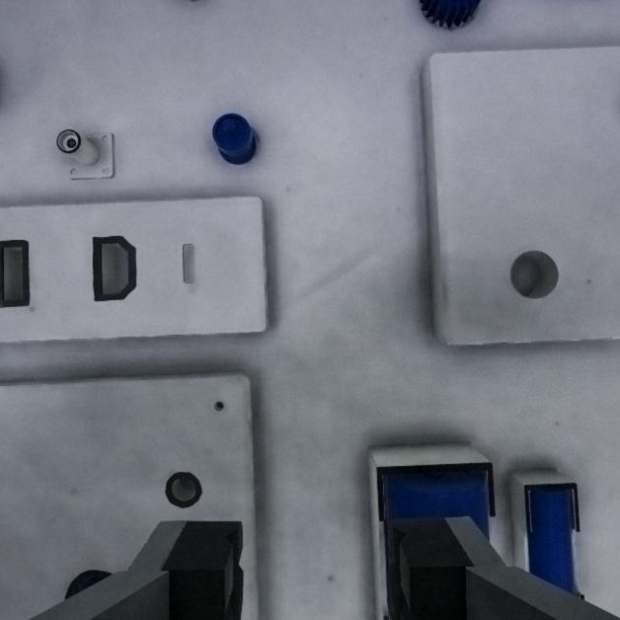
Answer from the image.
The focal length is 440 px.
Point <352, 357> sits 0.167 metres from the camera.
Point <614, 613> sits 0.171 metres from the camera.
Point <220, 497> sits 0.159 metres from the camera.
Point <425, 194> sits 0.165 metres from the camera.
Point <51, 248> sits 0.157 metres from the camera.
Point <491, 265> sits 0.153 metres from the camera.
